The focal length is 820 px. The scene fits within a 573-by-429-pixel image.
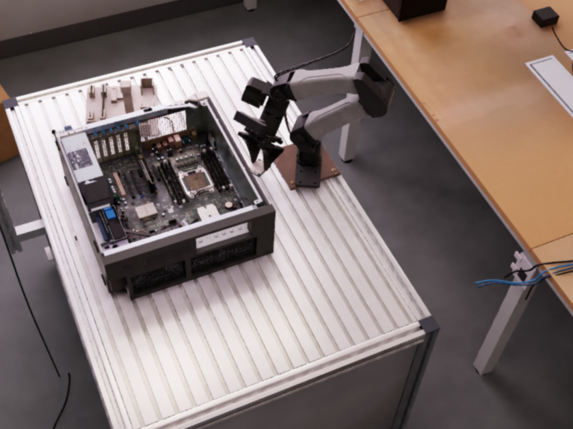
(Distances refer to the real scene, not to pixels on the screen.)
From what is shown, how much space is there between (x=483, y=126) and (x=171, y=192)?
1013mm

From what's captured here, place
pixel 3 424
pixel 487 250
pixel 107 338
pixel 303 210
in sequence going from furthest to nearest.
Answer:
pixel 487 250 > pixel 3 424 > pixel 303 210 > pixel 107 338

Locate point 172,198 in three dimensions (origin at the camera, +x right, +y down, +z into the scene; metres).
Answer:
(-0.300, -0.042, 2.160)

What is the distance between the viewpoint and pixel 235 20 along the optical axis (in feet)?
12.977

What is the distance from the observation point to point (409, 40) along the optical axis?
2766mm

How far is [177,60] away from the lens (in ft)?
8.468

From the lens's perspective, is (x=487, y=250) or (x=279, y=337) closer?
(x=279, y=337)

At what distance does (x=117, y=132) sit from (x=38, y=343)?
103.2 cm

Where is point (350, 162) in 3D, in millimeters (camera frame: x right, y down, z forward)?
(268, -219, 3419)

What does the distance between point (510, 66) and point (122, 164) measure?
4.357ft

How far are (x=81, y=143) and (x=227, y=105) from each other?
0.517 meters

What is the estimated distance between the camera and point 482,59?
272.4 centimetres

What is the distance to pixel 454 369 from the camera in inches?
111.94

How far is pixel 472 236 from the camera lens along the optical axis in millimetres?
3207

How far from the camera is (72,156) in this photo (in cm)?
206.9

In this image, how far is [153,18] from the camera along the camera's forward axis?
389.5 cm

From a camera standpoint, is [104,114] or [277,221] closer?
[277,221]

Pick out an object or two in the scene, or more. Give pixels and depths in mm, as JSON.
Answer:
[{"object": "adapter", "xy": [542, 20], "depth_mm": 2813}]
